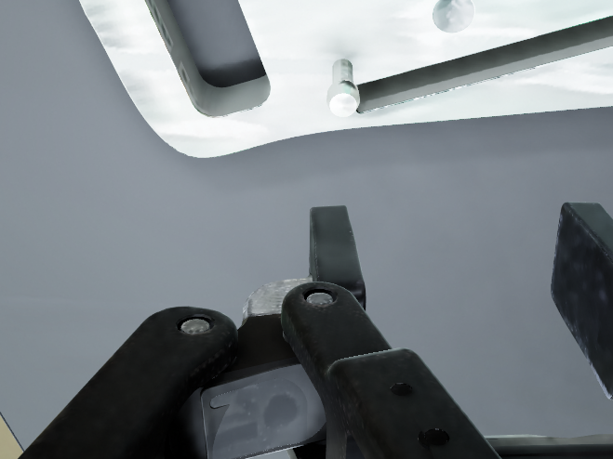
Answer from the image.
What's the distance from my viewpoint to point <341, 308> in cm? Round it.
12 cm
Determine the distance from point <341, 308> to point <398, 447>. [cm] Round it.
4 cm
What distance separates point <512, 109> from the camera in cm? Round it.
28 cm
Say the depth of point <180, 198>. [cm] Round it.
34 cm
